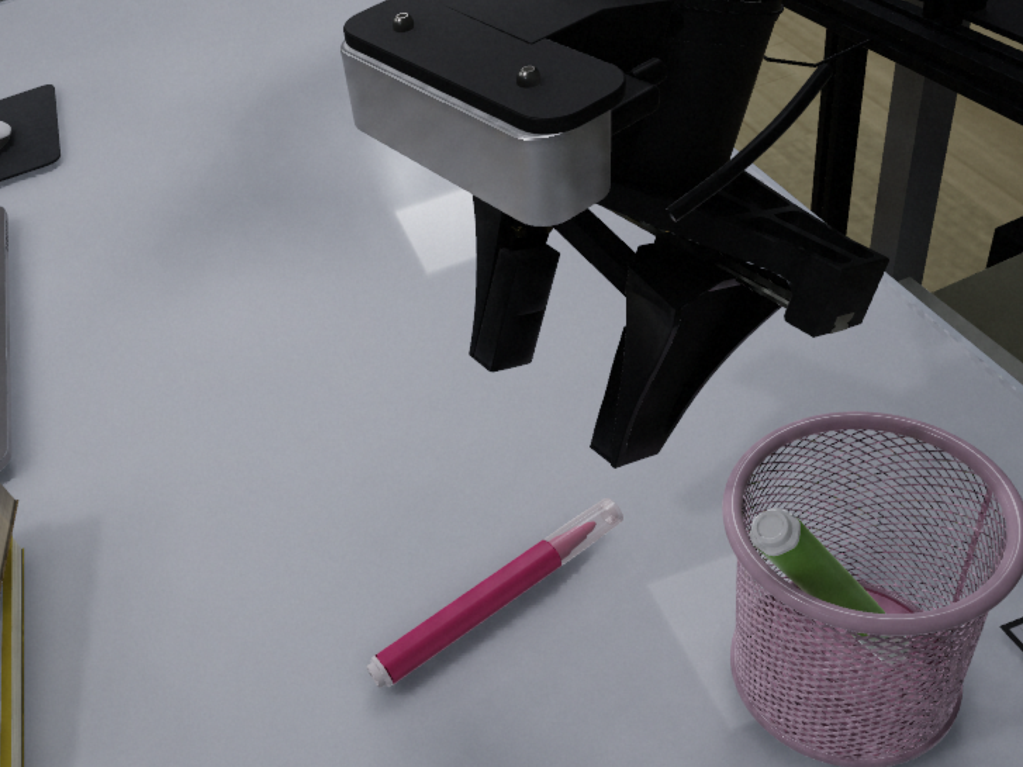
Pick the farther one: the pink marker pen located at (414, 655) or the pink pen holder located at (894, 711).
the pink marker pen
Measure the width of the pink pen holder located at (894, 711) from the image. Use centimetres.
8.4 centimeters
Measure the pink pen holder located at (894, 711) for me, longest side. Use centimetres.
12.4 centimeters
